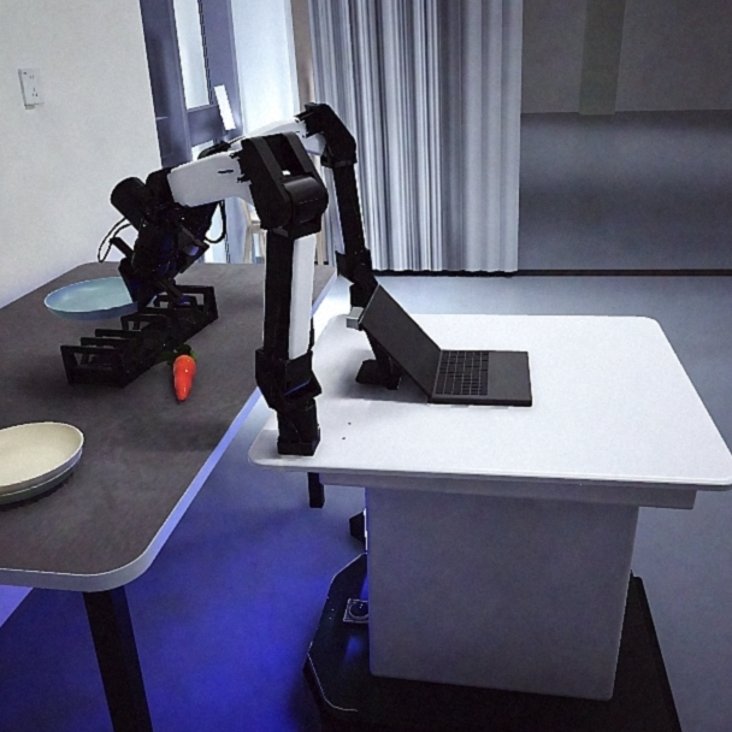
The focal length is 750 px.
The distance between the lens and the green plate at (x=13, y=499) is 1.01 metres.
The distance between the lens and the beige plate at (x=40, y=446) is 1.16 metres.
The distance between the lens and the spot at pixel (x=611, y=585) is 1.33 metres.
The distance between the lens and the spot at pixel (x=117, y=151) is 2.41 metres.
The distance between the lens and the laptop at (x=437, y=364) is 1.40 metres.
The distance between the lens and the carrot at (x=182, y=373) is 1.36 metres.
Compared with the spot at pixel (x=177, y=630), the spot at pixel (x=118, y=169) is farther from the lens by 0.57 metres.
